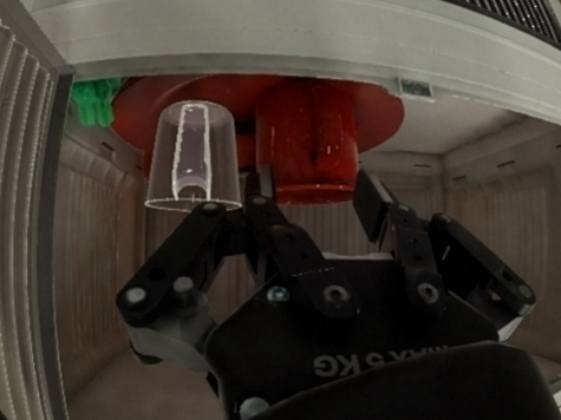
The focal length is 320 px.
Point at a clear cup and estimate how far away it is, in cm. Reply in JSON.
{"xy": [190, 181], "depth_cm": 22.4}
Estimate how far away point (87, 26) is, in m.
0.140
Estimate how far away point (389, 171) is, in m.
0.423
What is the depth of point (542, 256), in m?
0.221
